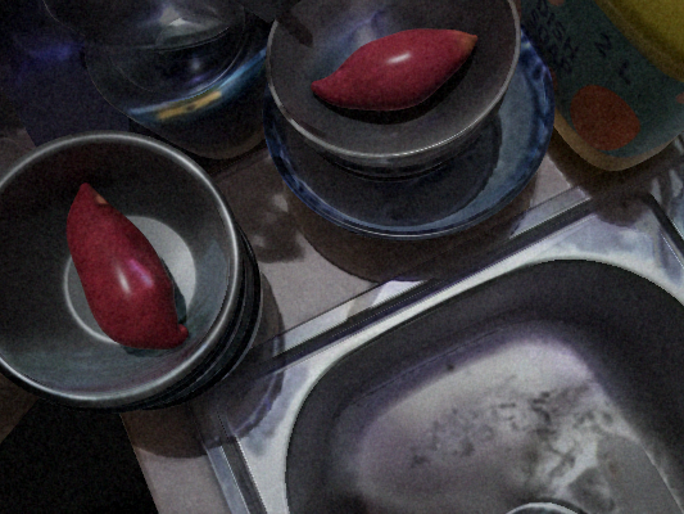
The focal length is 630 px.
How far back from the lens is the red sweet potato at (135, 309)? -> 31.7cm
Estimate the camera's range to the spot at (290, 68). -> 38.6cm
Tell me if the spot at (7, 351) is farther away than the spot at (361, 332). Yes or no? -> no
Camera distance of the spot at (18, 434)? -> 96.1cm
